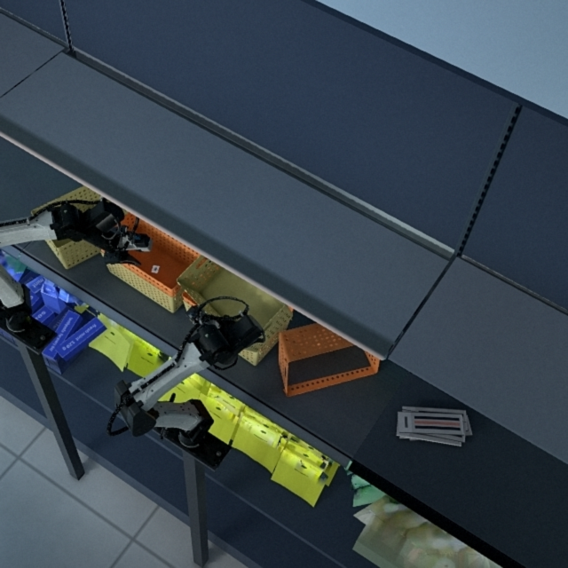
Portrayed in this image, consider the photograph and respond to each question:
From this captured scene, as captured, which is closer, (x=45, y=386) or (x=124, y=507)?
(x=45, y=386)

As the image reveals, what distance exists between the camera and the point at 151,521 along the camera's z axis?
11.025ft

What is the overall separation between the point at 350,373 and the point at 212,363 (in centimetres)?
61.9

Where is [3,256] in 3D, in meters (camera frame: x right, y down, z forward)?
(-1.023, -0.102, 3.067)

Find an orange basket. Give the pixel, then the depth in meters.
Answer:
(309, 343), 2.303 meters

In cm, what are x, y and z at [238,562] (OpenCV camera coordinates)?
(-17.9, 109.2, 329.3)

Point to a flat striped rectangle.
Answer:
(405,425)

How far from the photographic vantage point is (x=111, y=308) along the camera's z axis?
250.1cm

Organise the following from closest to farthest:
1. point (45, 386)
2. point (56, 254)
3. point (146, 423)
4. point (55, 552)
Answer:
point (146, 423), point (56, 254), point (45, 386), point (55, 552)

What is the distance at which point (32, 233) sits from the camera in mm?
2084

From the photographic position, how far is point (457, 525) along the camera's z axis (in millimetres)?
2203

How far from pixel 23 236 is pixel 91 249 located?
482 millimetres

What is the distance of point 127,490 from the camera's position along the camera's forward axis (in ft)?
11.23

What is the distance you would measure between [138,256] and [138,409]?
783 mm

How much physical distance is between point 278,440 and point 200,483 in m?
0.35

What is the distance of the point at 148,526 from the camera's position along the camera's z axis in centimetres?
334.8

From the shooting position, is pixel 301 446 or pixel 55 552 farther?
pixel 55 552

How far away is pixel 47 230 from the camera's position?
207.8 cm

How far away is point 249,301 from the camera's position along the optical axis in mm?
2267
